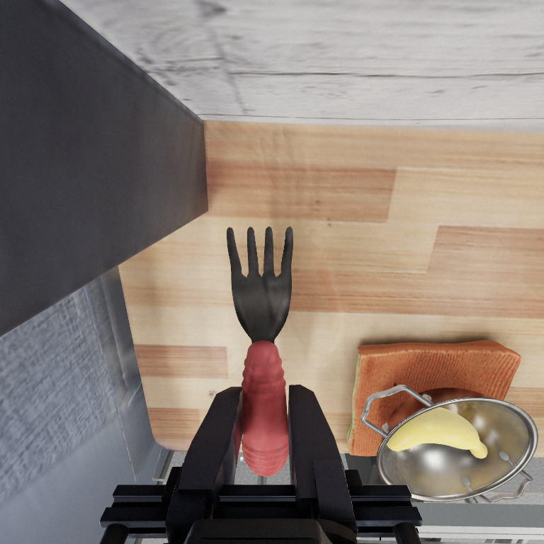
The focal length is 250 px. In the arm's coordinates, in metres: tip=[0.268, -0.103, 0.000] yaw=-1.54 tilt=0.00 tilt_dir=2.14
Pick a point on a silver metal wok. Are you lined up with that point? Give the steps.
Silver metal wok: pixel (508, 451)
Where the gripper would land: (267, 337)
Error right in the picture ≈ 0.162 m
Error up in the picture ≈ -0.068 m
Picture right, in the arm's axes = (cos(yaw), sin(yaw)) = (cos(-1.54), sin(-1.54)) = (0.031, -1.000)
Picture up, in the arm's axes = (-sin(yaw), cos(yaw)) = (1.000, 0.031)
Move = error right * picture right + error up * picture up = 0.162 * (0.031, -1.000) + (-0.068) * (1.000, 0.031) = (-0.063, -0.164) m
New position = tip + move = (0.268, -0.103) + (-0.063, -0.164) = (0.205, -0.267) m
Length of the move = sqrt((-0.063)^2 + (-0.164)^2) = 0.176 m
Lined up (within 0.02 m)? 0.176 >= 0.02, so no
